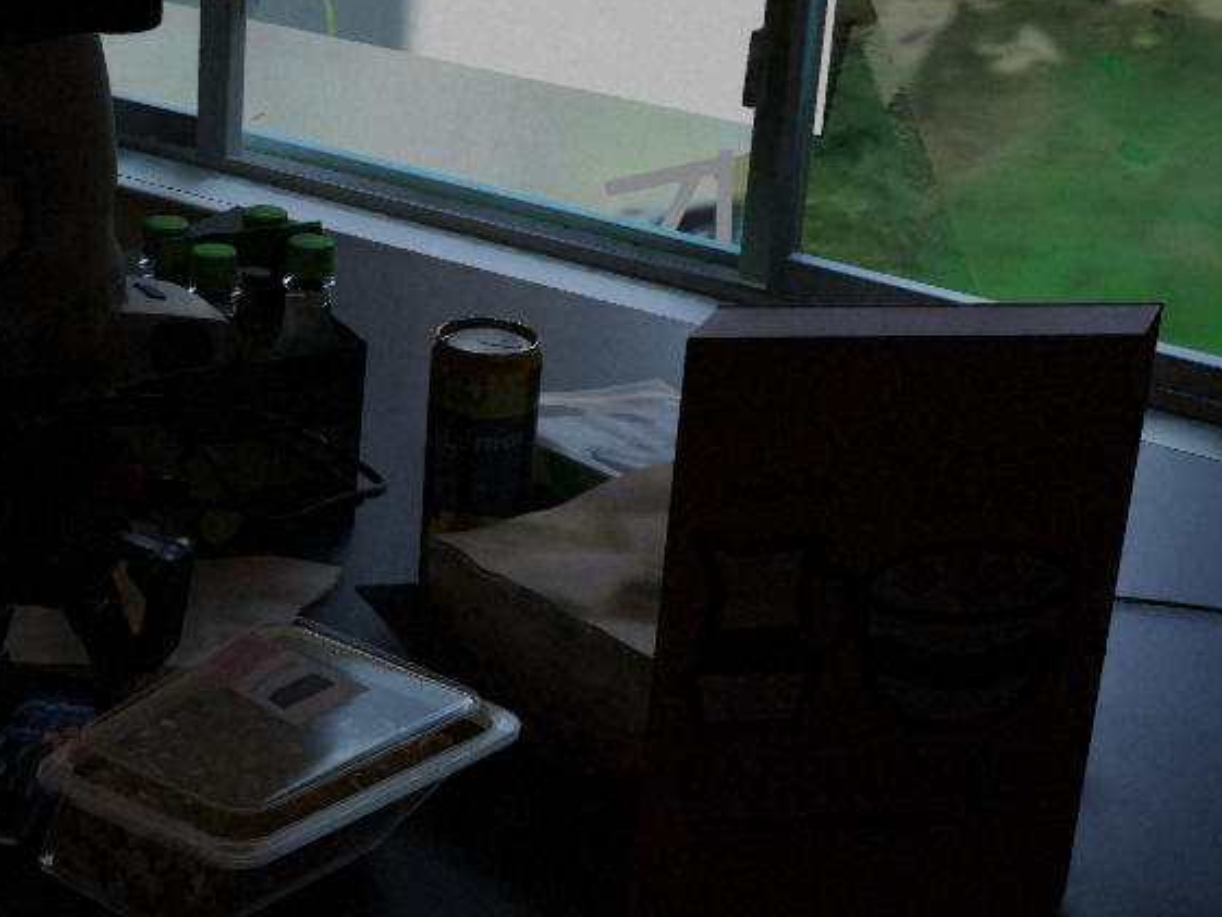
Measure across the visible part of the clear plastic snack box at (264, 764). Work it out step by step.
Physical span ≈ 18.2 cm
Edges: (69, 884), (421, 668)
Span in the image = √((421 - 69)² + (884 - 668)²) = 413 px
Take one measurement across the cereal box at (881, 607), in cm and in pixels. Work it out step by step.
Physical span ≈ 19.4 cm
Edges: (662, 585), (1108, 631)
Span in the image = √((1108 - 662)² + (631 - 585)²) = 448 px
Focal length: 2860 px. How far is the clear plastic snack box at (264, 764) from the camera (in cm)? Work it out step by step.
Distance = focal length · physical span / span in the image = 2860 · 18.2 / 413 = 126.0 cm
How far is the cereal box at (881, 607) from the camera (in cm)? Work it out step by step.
Distance = focal length · physical span / span in the image = 2860 · 19.4 / 448 = 123.8 cm
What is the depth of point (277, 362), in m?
1.527
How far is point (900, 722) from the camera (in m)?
1.193
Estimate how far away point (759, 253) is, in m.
2.647
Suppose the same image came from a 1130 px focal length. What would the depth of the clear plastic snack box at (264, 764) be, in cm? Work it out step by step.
Distance = focal length · physical span / span in the image = 1130 · 18.2 / 413 = 49.8 cm
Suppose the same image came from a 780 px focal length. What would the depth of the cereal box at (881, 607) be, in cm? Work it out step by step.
Distance = focal length · physical span / span in the image = 780 · 19.4 / 448 = 33.8 cm
